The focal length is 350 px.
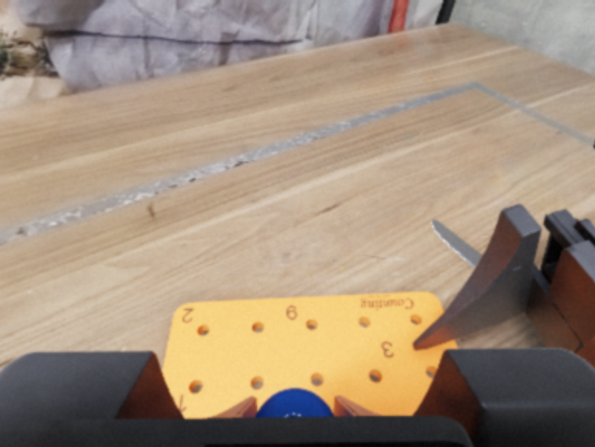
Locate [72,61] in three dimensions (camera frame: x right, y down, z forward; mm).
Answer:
(-313, -225, 496)

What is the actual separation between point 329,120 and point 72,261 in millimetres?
346

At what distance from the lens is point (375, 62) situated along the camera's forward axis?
630 mm

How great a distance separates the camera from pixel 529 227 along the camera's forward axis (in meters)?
0.174

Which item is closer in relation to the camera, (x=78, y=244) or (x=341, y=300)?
(x=341, y=300)

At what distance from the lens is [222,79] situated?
0.566 meters

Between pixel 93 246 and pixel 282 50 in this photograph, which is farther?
pixel 282 50

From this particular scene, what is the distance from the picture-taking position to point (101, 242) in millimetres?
327

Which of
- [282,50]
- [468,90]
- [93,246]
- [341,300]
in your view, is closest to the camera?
[341,300]

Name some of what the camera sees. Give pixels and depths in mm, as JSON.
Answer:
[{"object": "knife", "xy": [447, 238], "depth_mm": 337}]

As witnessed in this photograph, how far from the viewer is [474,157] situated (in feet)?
1.426

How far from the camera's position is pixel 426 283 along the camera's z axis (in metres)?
0.303

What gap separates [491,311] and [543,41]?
0.702 metres

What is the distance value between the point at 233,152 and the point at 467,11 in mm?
699

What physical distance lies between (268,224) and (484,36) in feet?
2.300

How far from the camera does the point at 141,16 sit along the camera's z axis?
517 mm

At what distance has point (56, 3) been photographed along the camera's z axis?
44.1 centimetres

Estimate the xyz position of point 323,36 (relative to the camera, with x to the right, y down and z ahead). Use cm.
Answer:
(4.9, -35.4, 67.1)
